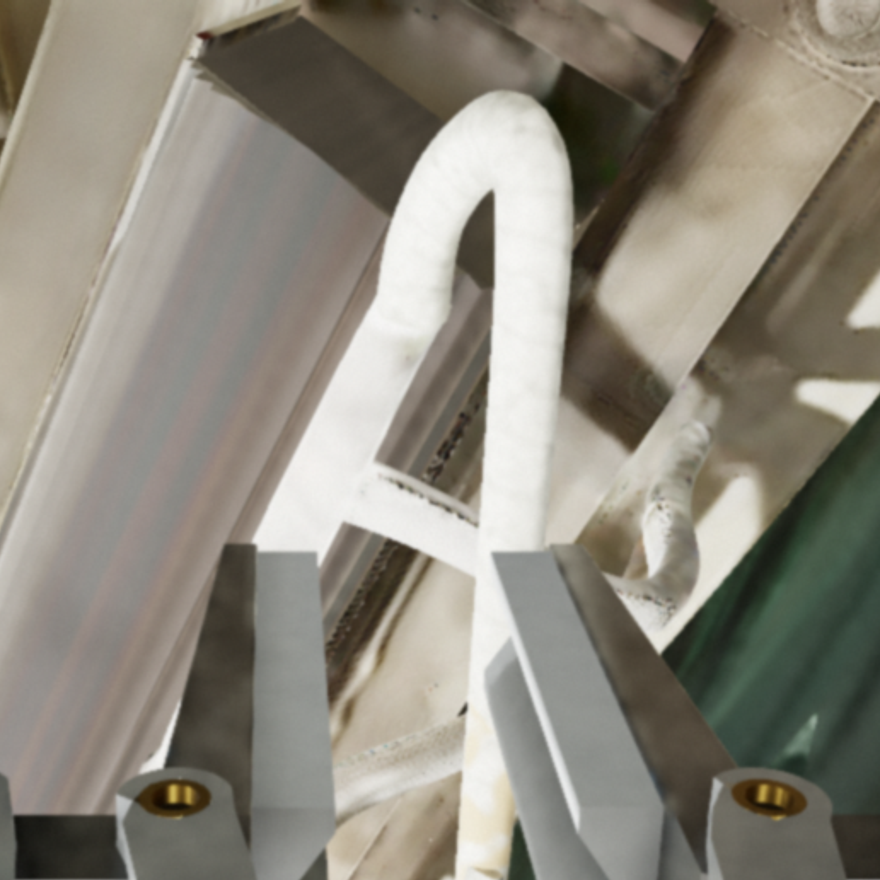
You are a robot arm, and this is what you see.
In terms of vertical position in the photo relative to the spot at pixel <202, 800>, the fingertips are further up.
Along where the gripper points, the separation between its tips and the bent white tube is 5.9 centimetres.
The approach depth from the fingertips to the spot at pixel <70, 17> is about 17.7 centimetres.
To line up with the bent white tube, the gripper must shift right.
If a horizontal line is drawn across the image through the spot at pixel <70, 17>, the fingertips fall below it.
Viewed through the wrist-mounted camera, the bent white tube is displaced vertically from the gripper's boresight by 5.5 centimetres up.
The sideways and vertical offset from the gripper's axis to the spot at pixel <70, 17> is 6.1 centimetres left and 6.5 centimetres up.
